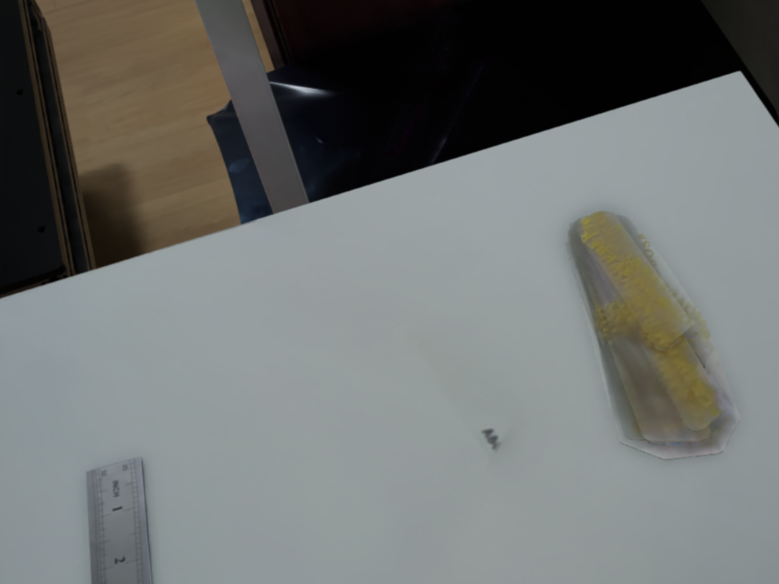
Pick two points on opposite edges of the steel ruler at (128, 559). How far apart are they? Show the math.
Real span ≈ 2.7 cm
Endpoints: (90, 563), (150, 558)
Span in pixels = sqrt((150 - 90)^2 + (563 - 558)^2) = 60 px
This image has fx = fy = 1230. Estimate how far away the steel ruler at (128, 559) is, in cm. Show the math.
Depth = focal length * real span / span in pixels = 1230 * 2.7 / 60 = 55.4 cm
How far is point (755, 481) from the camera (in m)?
0.531
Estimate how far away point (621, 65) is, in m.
1.303
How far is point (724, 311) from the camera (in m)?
0.587
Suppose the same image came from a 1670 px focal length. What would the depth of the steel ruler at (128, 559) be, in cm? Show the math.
Depth = focal length * real span / span in pixels = 1670 * 2.7 / 60 = 75.2 cm
